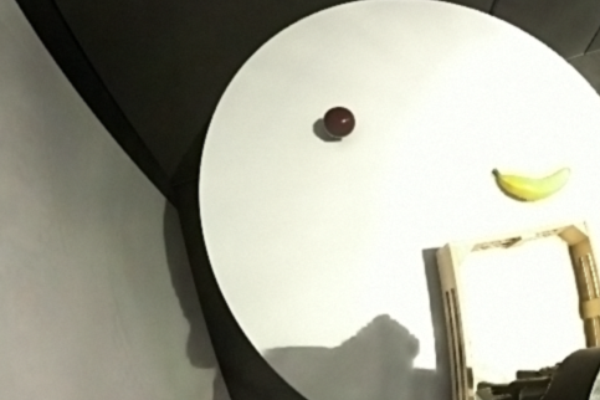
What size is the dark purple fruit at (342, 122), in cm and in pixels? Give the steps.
True span: about 5.2 cm
Endpoints: (323, 122), (355, 122)
Span in pixels = 355 - 323 = 32 px
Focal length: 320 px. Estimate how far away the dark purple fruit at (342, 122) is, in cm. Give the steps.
Distance = focal length * true span / span in pixels = 320 * 5.2 / 32 = 52.0 cm
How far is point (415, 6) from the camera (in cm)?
75.6
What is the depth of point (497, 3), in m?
1.038
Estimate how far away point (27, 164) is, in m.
0.400
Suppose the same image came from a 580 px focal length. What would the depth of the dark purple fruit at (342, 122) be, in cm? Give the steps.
Distance = focal length * true span / span in pixels = 580 * 5.2 / 32 = 94.2 cm
